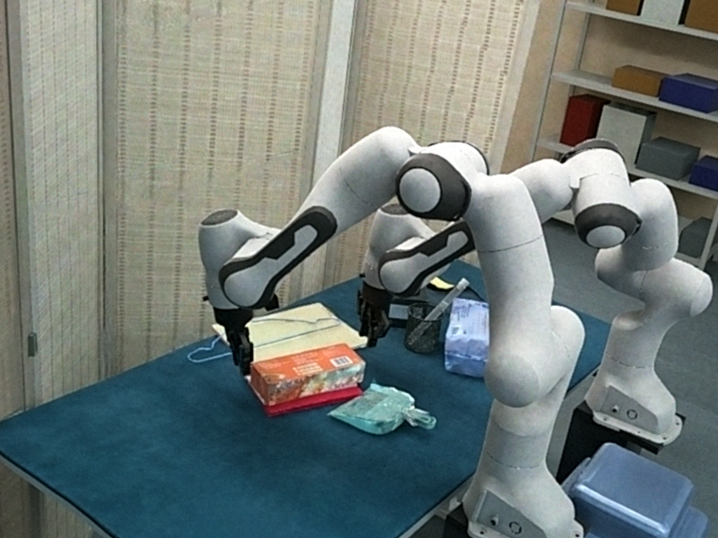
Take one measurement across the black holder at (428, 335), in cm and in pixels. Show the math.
Actual size ≈ 12.7 cm
Edge pixels: (421, 353), (426, 304)
Size in the image = √((426 - 421)² + (353 - 304)²) = 49 px
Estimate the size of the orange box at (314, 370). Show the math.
Actual size ≈ 23.8 cm
Edge pixels: (253, 386), (362, 358)
Size in the image = √((362 - 253)² + (386 - 358)²) = 113 px
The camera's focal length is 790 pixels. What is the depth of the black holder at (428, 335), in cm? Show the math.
Depth = focal length × actual size / size in the image = 790 × 12.7 / 49 = 204.8 cm
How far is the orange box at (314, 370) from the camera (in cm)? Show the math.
Depth = focal length × actual size / size in the image = 790 × 23.8 / 113 = 166.4 cm
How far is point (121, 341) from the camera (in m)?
2.069
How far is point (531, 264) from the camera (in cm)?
123.6
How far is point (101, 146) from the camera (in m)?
1.830
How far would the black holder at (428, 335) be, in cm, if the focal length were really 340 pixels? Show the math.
Depth = focal length × actual size / size in the image = 340 × 12.7 / 49 = 88.1 cm
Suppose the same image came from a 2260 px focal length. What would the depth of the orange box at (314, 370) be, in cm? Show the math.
Depth = focal length × actual size / size in the image = 2260 × 23.8 / 113 = 476.0 cm
